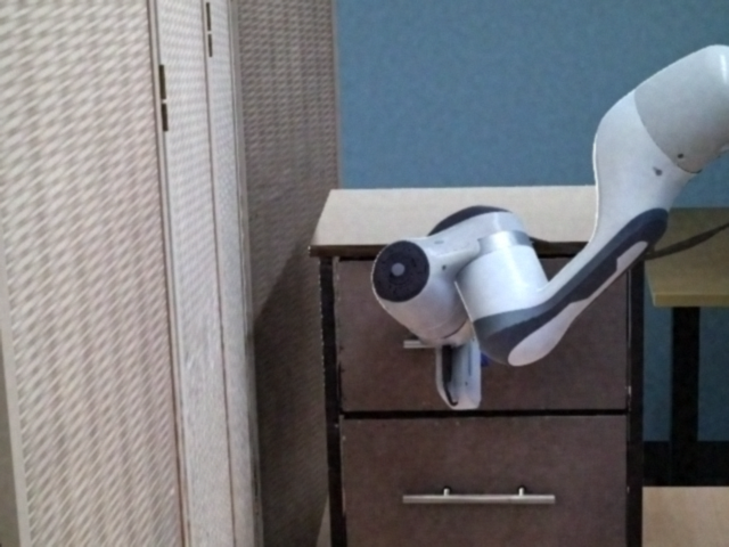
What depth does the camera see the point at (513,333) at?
2.0 m
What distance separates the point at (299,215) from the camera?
2.7 m
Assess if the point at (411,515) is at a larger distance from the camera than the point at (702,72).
Yes
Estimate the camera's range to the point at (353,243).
2.3 m
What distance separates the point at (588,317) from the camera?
2.3 m
